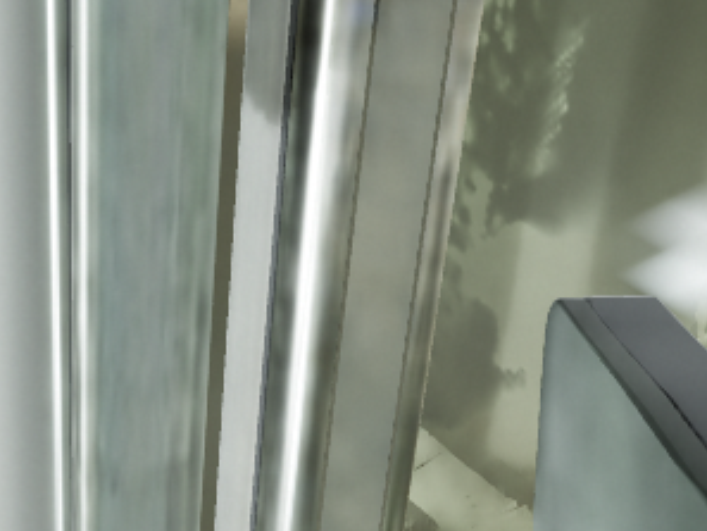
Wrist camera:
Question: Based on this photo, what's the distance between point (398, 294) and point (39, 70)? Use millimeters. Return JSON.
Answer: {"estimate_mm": 63}

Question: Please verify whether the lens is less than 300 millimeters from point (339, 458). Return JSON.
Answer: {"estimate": true}

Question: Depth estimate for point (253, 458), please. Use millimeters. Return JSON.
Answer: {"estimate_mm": 148}

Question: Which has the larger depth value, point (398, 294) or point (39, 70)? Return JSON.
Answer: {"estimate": "point (39, 70)"}

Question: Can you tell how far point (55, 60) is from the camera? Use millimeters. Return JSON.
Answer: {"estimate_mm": 176}

